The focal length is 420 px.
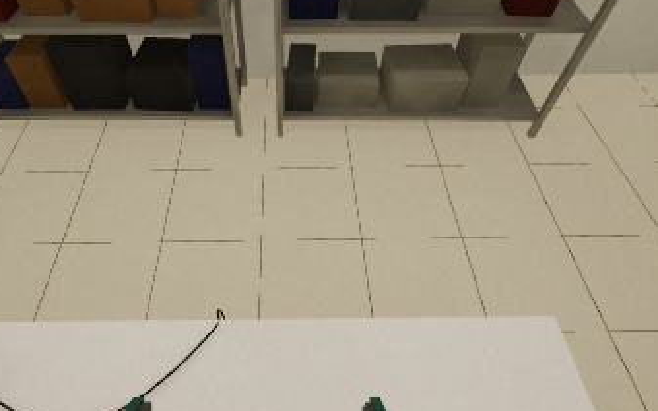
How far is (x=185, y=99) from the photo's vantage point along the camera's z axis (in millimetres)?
1913

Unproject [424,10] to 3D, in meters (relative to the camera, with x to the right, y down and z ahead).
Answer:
(0.348, -0.762, 1.794)

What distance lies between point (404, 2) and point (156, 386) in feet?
5.235

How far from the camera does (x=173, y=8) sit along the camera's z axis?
1641mm

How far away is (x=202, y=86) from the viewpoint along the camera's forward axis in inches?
74.18

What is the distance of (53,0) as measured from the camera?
159.0 cm

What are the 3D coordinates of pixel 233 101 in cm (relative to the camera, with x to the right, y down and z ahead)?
(-44.8, -45.7, 188.8)

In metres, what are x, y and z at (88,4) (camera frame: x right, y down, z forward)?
(-0.932, -0.759, 1.567)

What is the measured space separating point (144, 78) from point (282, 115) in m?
0.628

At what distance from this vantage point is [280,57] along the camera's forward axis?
174.7cm

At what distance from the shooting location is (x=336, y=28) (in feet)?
5.557

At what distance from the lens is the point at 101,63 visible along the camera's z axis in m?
1.752

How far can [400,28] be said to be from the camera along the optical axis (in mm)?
1719

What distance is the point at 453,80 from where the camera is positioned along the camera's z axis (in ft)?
6.447

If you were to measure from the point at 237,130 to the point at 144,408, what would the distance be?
1.959 meters
